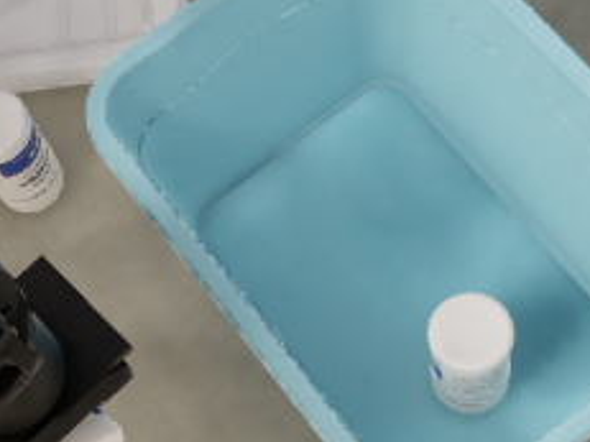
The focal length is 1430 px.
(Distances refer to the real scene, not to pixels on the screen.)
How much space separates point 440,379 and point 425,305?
7.5cm

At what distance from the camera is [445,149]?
894 millimetres

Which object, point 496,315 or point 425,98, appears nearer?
point 496,315

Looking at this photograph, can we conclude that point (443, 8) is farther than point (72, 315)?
Yes

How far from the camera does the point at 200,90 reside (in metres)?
0.81

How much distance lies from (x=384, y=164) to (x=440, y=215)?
4.9cm

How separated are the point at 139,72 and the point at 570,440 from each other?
29.4 centimetres

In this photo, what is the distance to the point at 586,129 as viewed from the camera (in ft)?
2.43

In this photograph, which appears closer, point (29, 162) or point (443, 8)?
point (443, 8)

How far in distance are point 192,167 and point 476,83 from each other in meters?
0.17

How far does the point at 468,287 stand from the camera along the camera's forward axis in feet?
2.81

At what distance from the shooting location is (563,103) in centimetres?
74.5

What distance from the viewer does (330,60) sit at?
86.8 cm

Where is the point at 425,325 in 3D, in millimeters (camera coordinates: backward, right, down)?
(-851, 77, 62)

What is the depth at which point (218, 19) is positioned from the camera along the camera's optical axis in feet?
2.53

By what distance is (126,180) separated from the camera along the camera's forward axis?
2.390 feet

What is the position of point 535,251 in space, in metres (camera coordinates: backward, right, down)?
(-0.862, 0.142, 0.019)
